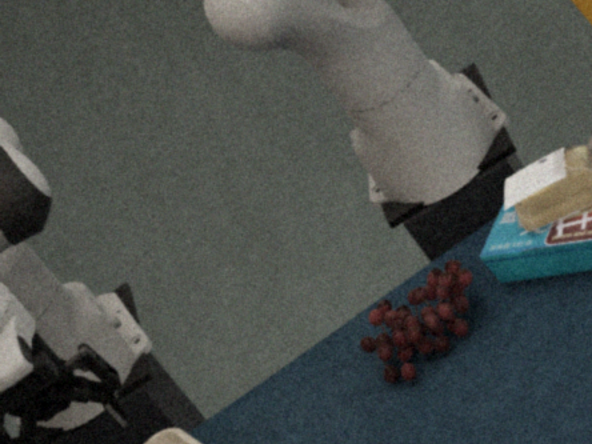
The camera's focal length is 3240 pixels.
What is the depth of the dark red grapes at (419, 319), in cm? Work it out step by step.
True span ≈ 13.2 cm
Opposite edges: (377, 355), (471, 276)
Apparent span = √((471 - 377)² + (355 - 276)²) = 123 px
Depth = focal length · true span / apparent span = 3240 · 13.2 / 123 = 347.7 cm
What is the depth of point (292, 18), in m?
3.52
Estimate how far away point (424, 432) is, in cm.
342.9
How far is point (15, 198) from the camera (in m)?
3.33
